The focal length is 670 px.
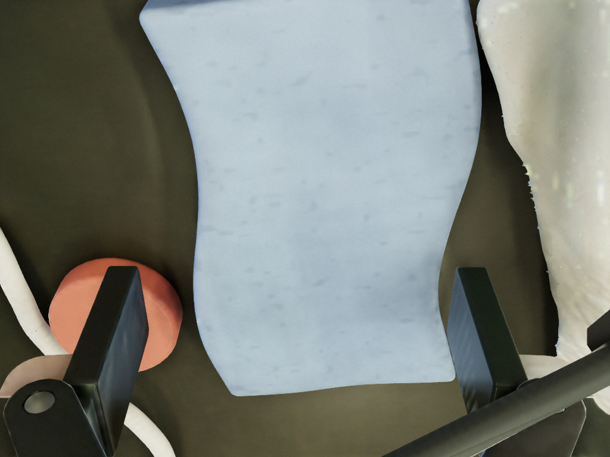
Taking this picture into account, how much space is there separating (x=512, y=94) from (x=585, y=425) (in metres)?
0.063

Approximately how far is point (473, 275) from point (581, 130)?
0.144 feet

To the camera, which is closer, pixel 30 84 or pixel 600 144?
pixel 600 144

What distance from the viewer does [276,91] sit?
0.454 feet

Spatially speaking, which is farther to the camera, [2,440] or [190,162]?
[190,162]

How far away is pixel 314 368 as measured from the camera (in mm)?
184

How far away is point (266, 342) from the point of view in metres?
0.178

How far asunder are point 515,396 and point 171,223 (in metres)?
0.124

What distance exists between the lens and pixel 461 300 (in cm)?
14.8

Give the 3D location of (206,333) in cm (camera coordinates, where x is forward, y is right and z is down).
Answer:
(17.6, -2.6, 2.8)

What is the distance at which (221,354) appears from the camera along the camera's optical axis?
0.591ft

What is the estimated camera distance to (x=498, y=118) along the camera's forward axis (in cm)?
16.5

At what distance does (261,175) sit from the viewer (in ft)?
0.492

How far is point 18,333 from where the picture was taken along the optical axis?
0.208m

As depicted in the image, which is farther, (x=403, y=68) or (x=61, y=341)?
(x=61, y=341)

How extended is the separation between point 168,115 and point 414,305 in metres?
0.078

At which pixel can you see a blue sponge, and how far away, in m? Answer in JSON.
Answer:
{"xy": [376, 193], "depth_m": 0.152}

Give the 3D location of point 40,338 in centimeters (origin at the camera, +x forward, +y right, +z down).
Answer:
(19.7, -7.8, 3.2)
